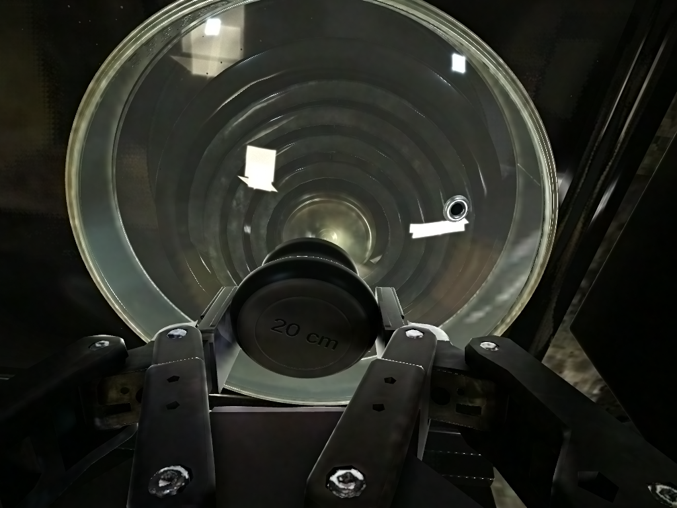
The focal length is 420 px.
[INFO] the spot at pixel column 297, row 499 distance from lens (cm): 6
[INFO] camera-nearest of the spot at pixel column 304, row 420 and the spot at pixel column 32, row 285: spot at pixel column 304, row 420
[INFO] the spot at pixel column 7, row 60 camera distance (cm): 19
